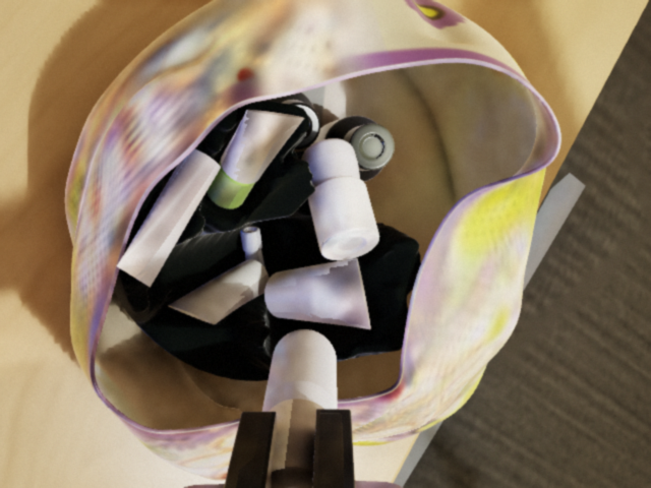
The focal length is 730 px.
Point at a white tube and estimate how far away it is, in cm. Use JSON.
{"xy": [334, 303], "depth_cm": 26.0}
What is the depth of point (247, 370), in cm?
28.8
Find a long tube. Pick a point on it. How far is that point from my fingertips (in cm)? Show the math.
Where the fingertips would meet: at (296, 448), depth ≈ 17.1 cm
Long tube: at (153, 257), depth ≈ 22.2 cm
Forward = object depth - fingertip depth = 22.2 - 17.1 = 5.1 cm
Right of the fingertips ≈ -4.6 cm
Down from the fingertips ≈ -4.4 cm
Total distance = sqrt(forward^2 + right^2 + down^2) = sqrt(5.1^2 + (-4.6)^2 + (-4.4)^2) = 8.2 cm
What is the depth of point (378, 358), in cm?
34.4
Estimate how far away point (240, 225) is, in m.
0.244
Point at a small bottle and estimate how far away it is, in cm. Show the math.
Position in the image: (334, 166)
Edge pixels: (309, 206), (367, 191)
Apparent span = sqrt((367 - 309)^2 + (206 - 191)^2) = 60 px
Actual span ≈ 2.1 cm
Depth = focal length * actual span / apparent span = 730 * 2.1 / 60 = 25.6 cm
